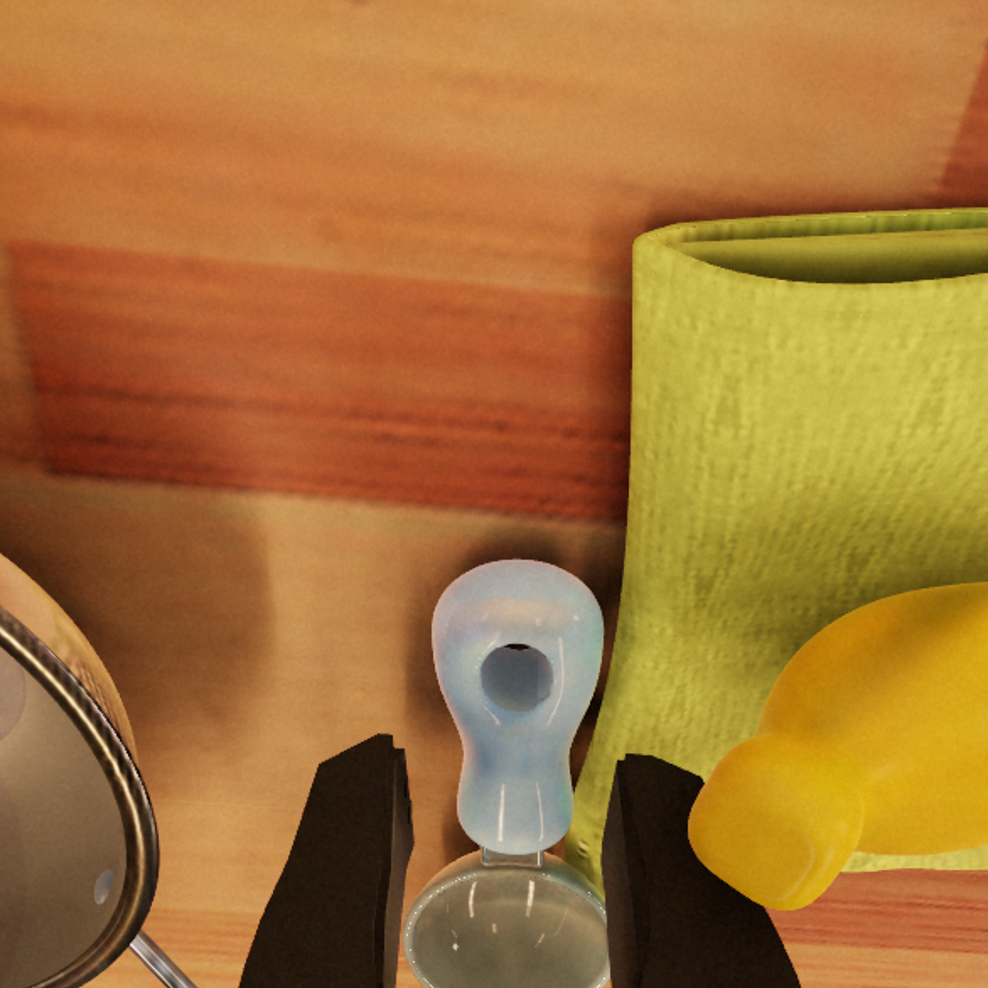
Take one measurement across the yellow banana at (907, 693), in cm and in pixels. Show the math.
Real size ≈ 2.8 cm
Opposite edges: (886, 597), (943, 852)
Size in the image = √((943 − 886)² + (852 − 597)²) = 261 px
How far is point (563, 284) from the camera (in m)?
0.10
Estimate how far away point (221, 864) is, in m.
0.15
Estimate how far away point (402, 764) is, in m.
0.11
